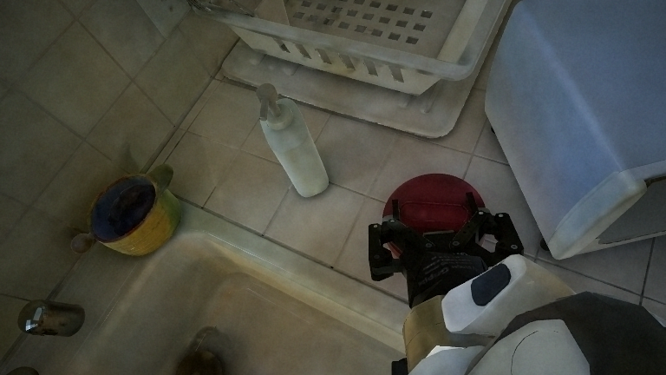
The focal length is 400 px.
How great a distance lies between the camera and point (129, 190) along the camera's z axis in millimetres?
552

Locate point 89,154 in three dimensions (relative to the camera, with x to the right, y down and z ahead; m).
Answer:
(-0.339, -0.045, 0.561)

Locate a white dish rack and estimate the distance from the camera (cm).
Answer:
[254,23], 56.9 cm

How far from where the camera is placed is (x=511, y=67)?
1.421 ft

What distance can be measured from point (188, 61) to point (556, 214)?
1.900ft

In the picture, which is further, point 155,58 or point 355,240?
point 155,58

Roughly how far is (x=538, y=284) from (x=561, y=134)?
6.92 inches

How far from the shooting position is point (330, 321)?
674 millimetres

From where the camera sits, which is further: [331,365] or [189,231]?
[331,365]

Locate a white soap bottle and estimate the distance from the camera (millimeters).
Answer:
(301, 154), 484 millimeters

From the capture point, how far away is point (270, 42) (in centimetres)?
64.0

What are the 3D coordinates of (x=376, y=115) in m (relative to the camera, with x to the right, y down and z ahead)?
(0.067, -0.111, 0.614)

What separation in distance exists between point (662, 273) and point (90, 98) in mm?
730

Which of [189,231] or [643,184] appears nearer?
[643,184]

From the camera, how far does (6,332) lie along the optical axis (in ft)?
1.771

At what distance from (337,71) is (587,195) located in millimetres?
406

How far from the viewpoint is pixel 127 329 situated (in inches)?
22.71

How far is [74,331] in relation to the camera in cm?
54.3

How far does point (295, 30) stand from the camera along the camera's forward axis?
54.5 cm
